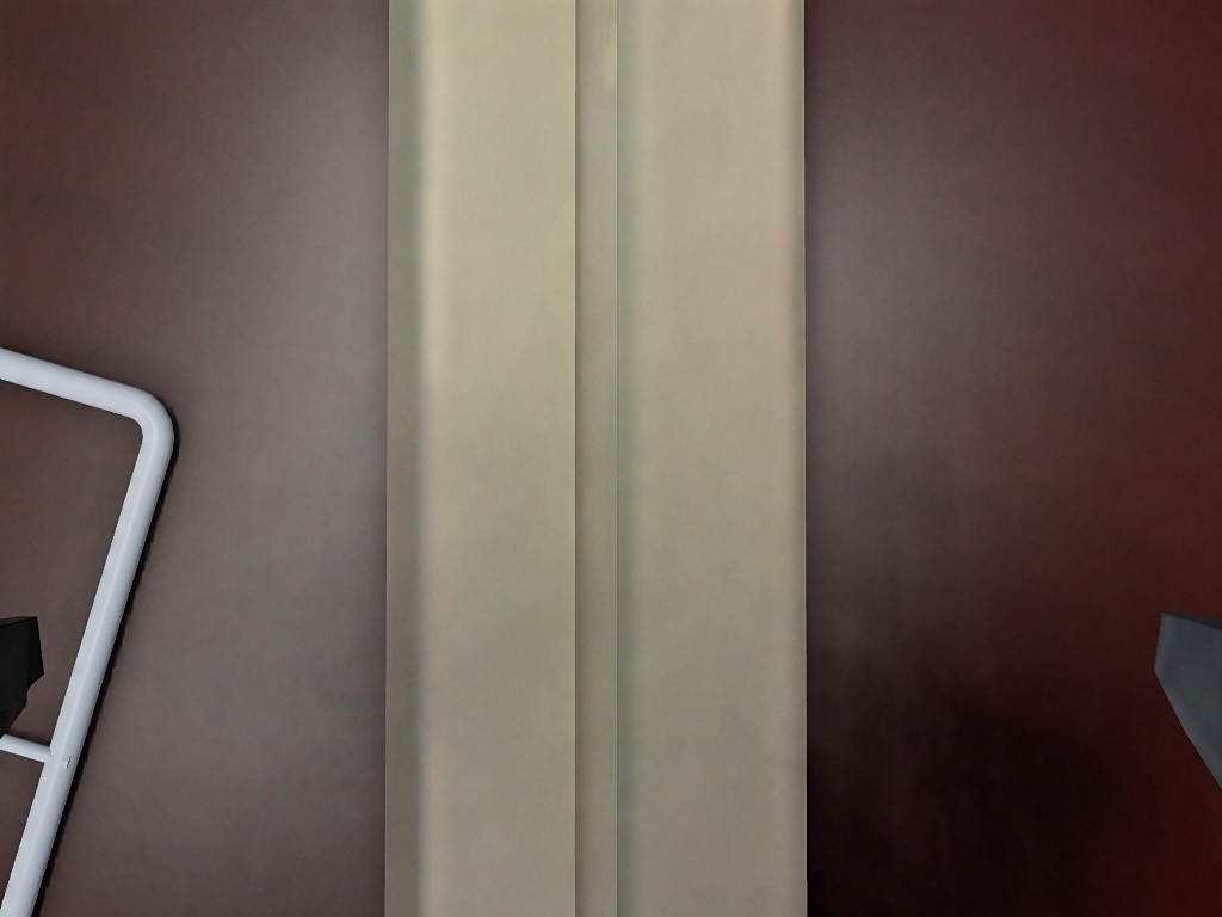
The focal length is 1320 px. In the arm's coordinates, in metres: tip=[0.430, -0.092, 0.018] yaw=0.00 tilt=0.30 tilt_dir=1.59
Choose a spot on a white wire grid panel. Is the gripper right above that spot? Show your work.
White wire grid panel: at (53, 783)
Spot straight below the gripper: (609, 576)
Gap right in the picture: about -0.076 m
Gap up in the picture: about -0.029 m
Picture right, in the arm's axes = (cos(yaw), sin(yaw)) = (cos(0.00), sin(0.00)) = (1.000, 0.000)
Picture up, in the arm's axes = (-sin(yaw), cos(yaw)) = (0.000, 1.000)
Move = gap right * picture right + gap up * picture up = -0.076 * (1.000, 0.000) + (-0.029) * (0.000, 1.000) = (-0.076, -0.029) m
New position = tip + move = (0.430, -0.092) + (-0.076, -0.029) = (0.354, -0.121) m
Distance to move = sqrt((-0.076)^2 + (-0.029)^2) = 0.081 m
Lined up (within 0.02 m)? 0.081 >= 0.02, so no
